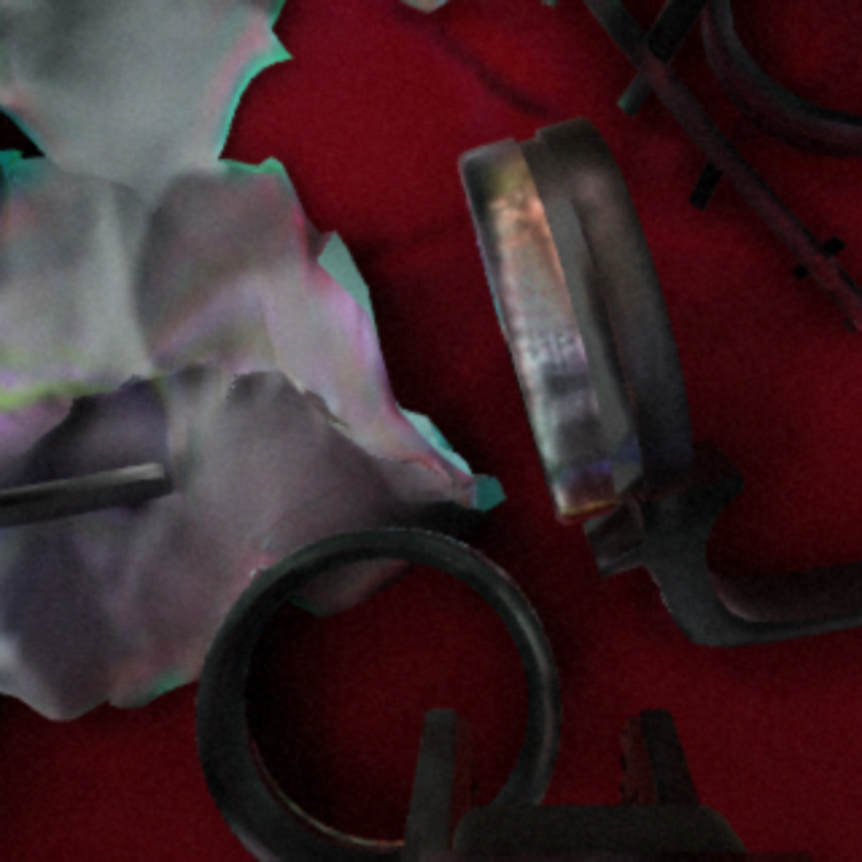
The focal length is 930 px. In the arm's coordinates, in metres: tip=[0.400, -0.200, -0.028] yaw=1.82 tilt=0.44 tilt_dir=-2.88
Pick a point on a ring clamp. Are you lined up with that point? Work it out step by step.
Ring clamp: at (769, 98)
Where the gripper would land: (541, 719)
Gap right in the picture ~ 0.049 m
Gap up in the picture ~ 0.129 m
Picture right, in the arm's axes = (cos(yaw), sin(yaw)) = (cos(1.82), sin(1.82)) = (-0.247, 0.969)
Picture up, in the arm's axes = (-sin(yaw), cos(yaw)) = (-0.969, -0.247)
Move = gap right * picture right + gap up * picture up = 0.049 * (-0.247, 0.969) + 0.129 * (-0.969, -0.247) = (-0.137, 0.016) m
Goal = tip + move = (0.400, -0.200) + (-0.137, 0.016) = (0.263, -0.184) m
Length of the move = sqrt((-0.137)**2 + 0.016**2) = 0.138 m
Lined up (within 0.02 m)? 0.138 >= 0.02, so no
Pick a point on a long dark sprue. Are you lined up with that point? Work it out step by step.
Long dark sprue: at (766, 203)
Where the gripper would land: (541, 719)
Gap right in the picture ~ 0.049 m
Gap up in the picture ~ 0.108 m
Picture right, in the arm's axes = (cos(yaw), sin(yaw)) = (cos(1.82), sin(1.82)) = (-0.247, 0.969)
Picture up, in the arm's axes = (-sin(yaw), cos(yaw)) = (-0.969, -0.247)
Move = gap right * picture right + gap up * picture up = 0.049 * (-0.247, 0.969) + 0.108 * (-0.969, -0.247) = (-0.117, 0.021) m
Goal = tip + move = (0.400, -0.200) + (-0.117, 0.021) = (0.283, -0.179) m
Length of the move = sqrt((-0.117)**2 + 0.021**2) = 0.119 m
Lined up (within 0.02 m)? 0.119 >= 0.02, so no
